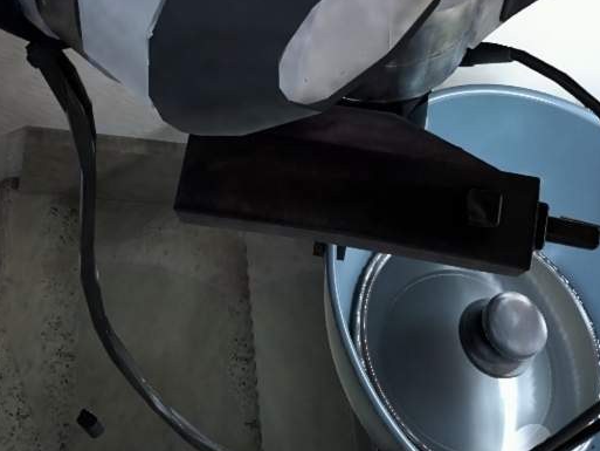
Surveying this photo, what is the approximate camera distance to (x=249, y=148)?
327 mm

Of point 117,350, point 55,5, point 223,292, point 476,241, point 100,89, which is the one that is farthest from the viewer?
point 223,292

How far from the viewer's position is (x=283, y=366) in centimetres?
78.1

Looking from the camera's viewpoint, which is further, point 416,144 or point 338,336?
point 338,336

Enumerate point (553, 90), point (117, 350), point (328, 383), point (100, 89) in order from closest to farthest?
1. point (117, 350)
2. point (328, 383)
3. point (100, 89)
4. point (553, 90)

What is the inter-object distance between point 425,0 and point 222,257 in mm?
716

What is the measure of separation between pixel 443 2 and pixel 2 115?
0.605 metres

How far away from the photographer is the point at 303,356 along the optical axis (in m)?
0.736

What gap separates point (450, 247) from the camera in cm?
31.9

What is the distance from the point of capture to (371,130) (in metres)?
0.333

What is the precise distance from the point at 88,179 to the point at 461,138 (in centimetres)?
36.7

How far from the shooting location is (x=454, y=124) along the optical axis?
59.3 cm

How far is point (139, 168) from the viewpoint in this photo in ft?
2.905

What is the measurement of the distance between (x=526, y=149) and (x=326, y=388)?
9.26 inches

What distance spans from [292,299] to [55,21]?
550 millimetres

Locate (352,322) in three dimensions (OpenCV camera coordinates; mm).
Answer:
(35, 64, 582)

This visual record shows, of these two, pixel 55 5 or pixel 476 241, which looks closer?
pixel 55 5

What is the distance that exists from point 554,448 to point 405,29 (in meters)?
0.223

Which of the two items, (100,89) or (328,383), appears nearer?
(328,383)

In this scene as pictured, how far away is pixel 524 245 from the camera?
0.319 metres

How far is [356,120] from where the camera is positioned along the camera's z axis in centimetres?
33.6

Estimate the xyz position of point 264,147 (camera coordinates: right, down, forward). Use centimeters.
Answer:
(-1.3, -2.9, 32.7)

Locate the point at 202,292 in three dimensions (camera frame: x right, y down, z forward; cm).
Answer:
(-10.1, 6.9, 92.9)
